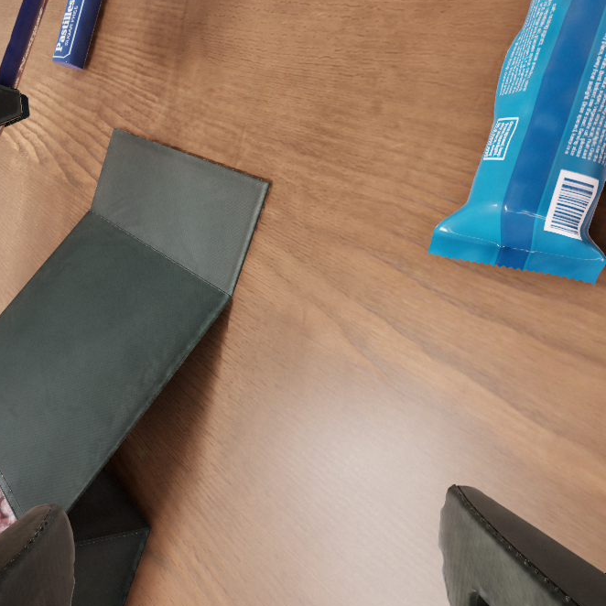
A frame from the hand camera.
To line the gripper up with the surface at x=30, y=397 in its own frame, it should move 5.7 inches left and 5.9 inches down.
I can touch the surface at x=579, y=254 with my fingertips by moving 4.8 inches right, 0.1 inches up and 4.7 inches forward.
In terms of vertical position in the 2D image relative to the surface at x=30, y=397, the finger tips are further down.
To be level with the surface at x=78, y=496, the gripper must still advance 7.6 inches.
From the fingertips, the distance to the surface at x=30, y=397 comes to 13.5 inches.
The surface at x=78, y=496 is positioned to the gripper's left.
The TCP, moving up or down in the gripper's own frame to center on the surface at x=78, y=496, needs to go 6.5 inches down.
